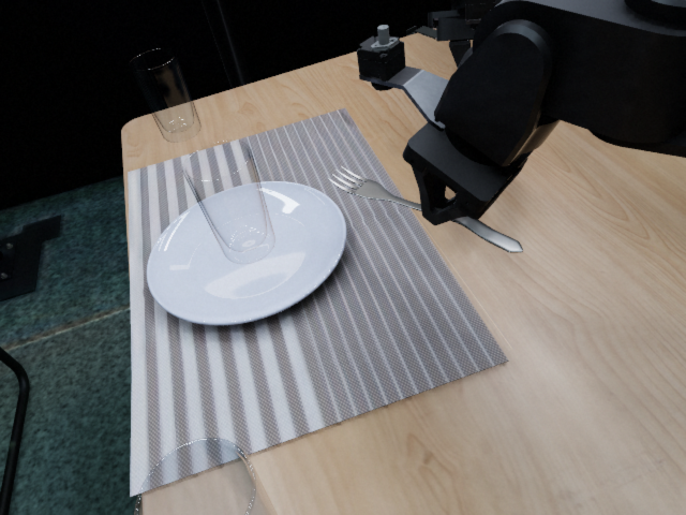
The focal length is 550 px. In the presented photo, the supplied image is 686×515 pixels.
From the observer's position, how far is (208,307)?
51.0 cm

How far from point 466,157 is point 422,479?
22.0 cm

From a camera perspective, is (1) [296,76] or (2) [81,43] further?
(2) [81,43]

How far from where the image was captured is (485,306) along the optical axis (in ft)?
1.552

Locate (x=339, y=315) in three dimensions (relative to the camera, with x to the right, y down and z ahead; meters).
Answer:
(-0.003, 0.052, 0.488)

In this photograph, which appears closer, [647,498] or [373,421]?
[647,498]

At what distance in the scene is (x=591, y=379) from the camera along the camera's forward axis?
0.409 meters

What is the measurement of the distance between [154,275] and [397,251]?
0.241m

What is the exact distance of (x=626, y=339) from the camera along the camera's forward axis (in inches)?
16.87

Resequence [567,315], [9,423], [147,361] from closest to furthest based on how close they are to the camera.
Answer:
[567,315], [147,361], [9,423]

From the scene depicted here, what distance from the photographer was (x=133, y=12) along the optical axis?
1.750 m

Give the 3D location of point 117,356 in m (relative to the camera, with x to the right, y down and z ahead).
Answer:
(-0.599, 0.263, 1.452)

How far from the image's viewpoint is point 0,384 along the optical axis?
144.7 centimetres

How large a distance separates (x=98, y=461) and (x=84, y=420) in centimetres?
13.2

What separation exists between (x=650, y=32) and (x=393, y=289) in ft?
0.987

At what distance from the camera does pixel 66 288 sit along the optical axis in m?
1.681

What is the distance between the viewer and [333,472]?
0.389m

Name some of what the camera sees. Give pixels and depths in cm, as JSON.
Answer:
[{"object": "silver fork", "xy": [381, 193], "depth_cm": 48.8}, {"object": "clear drinking glass", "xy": [226, 211], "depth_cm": 49.2}, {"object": "white round plate", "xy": [311, 250], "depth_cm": 54.8}]
